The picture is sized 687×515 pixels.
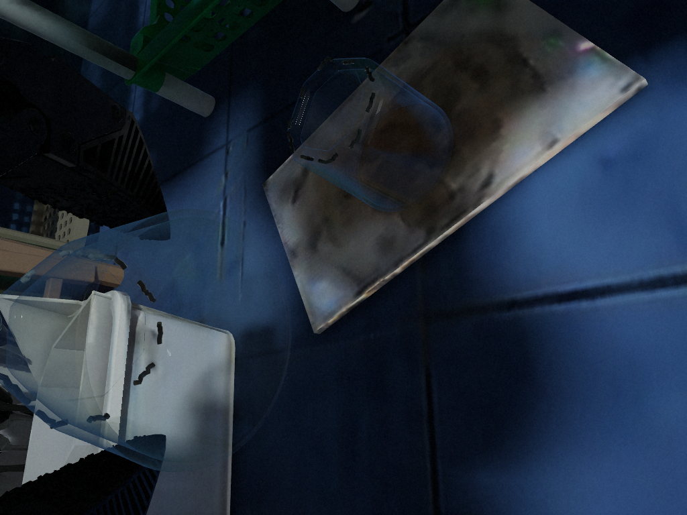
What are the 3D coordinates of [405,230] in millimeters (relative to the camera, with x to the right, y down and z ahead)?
(37, -16, 309)

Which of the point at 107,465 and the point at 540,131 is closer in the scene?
the point at 107,465

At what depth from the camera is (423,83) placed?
32.5cm

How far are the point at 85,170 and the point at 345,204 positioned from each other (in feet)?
0.751

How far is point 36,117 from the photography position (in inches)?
4.42

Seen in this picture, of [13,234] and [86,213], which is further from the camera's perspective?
[13,234]

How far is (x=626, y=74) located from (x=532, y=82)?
0.047 meters

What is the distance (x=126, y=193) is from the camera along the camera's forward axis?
0.488 ft

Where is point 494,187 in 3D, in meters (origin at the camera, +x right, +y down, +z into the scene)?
(0.081, -0.038, 0.276)

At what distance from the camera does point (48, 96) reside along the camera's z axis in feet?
0.382

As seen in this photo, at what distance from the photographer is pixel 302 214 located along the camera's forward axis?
375 millimetres

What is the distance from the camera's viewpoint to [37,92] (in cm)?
11.3

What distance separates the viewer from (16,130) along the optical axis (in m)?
0.106

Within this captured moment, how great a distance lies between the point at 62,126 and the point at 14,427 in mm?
348

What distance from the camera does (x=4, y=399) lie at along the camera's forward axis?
0.365m
